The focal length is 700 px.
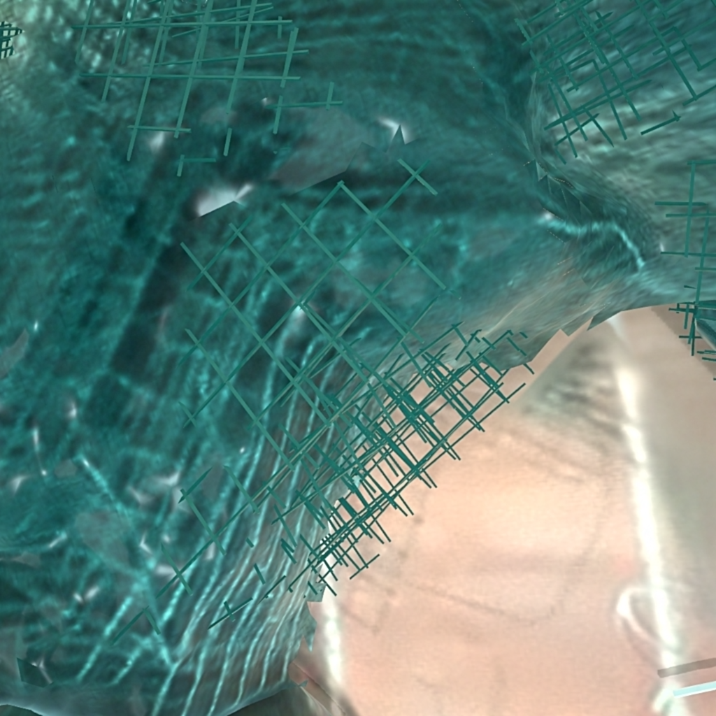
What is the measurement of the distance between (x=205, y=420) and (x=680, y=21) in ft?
0.483

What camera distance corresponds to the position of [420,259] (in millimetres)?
155

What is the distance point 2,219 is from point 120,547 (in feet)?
0.259

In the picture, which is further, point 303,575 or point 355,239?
point 303,575

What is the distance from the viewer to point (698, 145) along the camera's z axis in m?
0.172

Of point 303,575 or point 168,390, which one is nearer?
point 168,390

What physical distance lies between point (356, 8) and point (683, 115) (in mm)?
86

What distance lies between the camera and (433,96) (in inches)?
6.24

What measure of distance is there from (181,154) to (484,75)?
74 millimetres

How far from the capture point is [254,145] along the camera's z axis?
0.169 meters

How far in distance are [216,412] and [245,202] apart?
2.12 inches

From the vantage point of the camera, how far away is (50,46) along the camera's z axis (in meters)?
0.173

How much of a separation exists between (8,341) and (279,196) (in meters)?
0.071

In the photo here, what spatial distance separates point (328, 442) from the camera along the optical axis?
198mm

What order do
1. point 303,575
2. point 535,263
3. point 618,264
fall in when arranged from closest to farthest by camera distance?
point 535,263
point 618,264
point 303,575

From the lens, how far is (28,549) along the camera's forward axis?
16.8cm

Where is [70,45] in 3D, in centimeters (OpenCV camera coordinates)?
(-7.3, -7.9, 17.8)

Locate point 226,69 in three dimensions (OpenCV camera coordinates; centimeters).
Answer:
(-3.2, -6.9, 16.8)

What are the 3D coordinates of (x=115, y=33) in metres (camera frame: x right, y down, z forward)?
(-0.065, -0.087, 0.187)

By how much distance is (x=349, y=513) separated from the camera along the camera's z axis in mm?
219

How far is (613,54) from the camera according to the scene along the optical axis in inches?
7.24

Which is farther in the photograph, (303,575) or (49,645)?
(303,575)

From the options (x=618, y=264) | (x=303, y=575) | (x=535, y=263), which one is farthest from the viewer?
(x=303, y=575)
